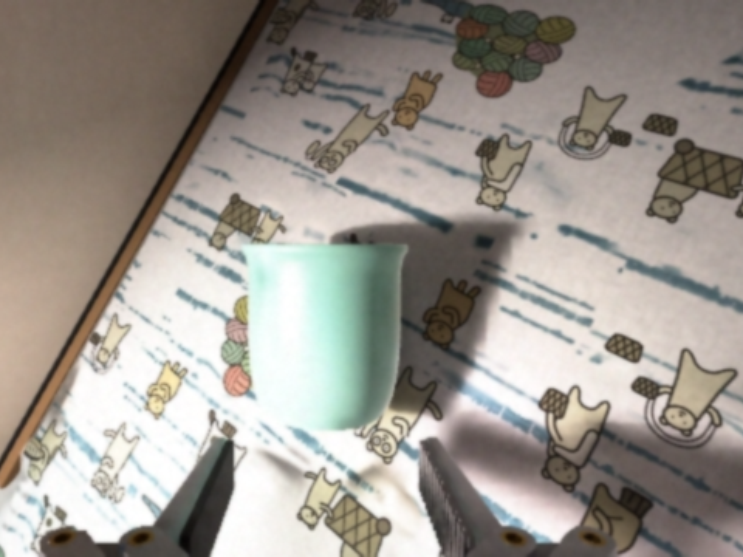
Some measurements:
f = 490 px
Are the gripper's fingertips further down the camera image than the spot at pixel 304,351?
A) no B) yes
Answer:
B) yes
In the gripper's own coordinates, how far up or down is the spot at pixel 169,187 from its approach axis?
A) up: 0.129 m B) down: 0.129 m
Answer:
A) up: 0.129 m
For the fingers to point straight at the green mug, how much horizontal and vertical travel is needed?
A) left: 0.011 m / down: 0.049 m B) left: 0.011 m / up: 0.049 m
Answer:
B) left: 0.011 m / up: 0.049 m
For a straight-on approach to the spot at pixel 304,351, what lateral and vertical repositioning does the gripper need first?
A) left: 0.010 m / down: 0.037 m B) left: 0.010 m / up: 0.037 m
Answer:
B) left: 0.010 m / up: 0.037 m
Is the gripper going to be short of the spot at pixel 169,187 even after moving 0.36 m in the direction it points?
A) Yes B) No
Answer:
B) No
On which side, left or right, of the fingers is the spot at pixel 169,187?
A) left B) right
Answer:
A) left
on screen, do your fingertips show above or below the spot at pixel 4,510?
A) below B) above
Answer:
B) above
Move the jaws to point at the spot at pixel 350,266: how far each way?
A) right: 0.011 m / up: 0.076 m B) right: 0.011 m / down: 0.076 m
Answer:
A) right: 0.011 m / up: 0.076 m
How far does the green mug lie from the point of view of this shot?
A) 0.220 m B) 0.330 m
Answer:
A) 0.220 m
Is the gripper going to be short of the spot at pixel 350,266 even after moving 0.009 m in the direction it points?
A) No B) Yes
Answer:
B) Yes
